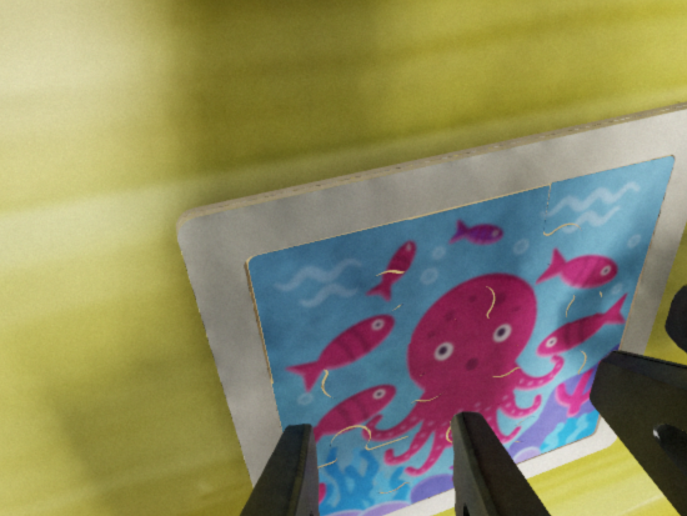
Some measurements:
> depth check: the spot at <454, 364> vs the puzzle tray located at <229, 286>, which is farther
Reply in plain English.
Of the spot at <454, 364> and the puzzle tray located at <229, 286>, the more remote from the camera is the spot at <454, 364>.
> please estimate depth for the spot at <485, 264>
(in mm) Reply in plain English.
Measured from the camera, the spot at <485, 264> is 110 millimeters away.
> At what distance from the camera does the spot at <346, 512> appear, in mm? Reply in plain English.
The distance between the lens and the spot at <346, 512> is 140 millimeters.
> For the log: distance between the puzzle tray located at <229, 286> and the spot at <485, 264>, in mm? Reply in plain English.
A straight line from the puzzle tray located at <229, 286> to the spot at <485, 264> would be 52 millimeters long.
